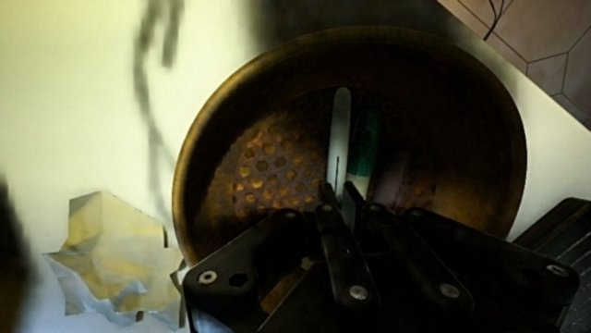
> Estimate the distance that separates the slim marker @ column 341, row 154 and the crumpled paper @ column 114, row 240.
about 219mm
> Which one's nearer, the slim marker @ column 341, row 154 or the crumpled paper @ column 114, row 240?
the slim marker
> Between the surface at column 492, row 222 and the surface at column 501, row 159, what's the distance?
about 52mm
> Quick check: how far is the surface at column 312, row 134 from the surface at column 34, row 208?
about 245mm
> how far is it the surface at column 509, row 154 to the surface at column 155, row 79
about 256mm
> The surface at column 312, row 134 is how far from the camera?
about 210mm
